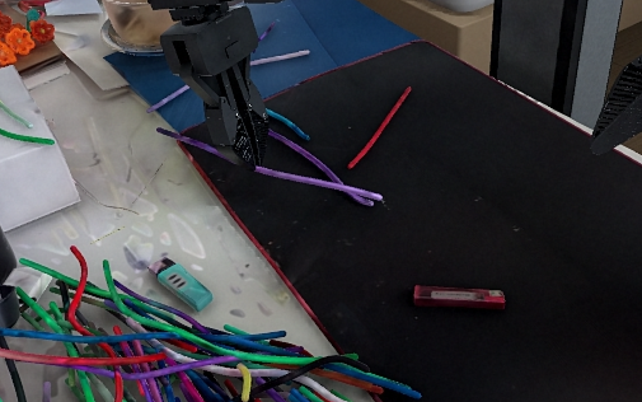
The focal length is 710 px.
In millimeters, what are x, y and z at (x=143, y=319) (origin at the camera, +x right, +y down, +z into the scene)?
(-154, 102, 609)

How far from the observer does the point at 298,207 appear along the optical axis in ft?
2.513

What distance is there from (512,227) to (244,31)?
1.090 feet

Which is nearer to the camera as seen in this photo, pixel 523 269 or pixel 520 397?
pixel 520 397

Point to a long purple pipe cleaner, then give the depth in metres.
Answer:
[346, 190], 0.718 metres

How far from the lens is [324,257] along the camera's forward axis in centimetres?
70.6

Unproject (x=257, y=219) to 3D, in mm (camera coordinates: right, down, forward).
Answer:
(-69, 20, 762)

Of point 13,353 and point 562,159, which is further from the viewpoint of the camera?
point 562,159

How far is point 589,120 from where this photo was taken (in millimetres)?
1028

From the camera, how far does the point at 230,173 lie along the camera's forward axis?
0.828 m

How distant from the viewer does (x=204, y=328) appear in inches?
23.85

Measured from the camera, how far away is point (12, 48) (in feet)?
3.478

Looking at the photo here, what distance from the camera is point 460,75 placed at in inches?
37.32

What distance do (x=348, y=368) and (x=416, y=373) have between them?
5.6 cm

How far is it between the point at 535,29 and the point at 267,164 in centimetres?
42.1

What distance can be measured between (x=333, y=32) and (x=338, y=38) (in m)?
0.022

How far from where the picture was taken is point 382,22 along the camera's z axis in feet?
3.578

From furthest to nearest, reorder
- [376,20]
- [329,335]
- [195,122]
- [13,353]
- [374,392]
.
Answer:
[376,20], [195,122], [329,335], [374,392], [13,353]
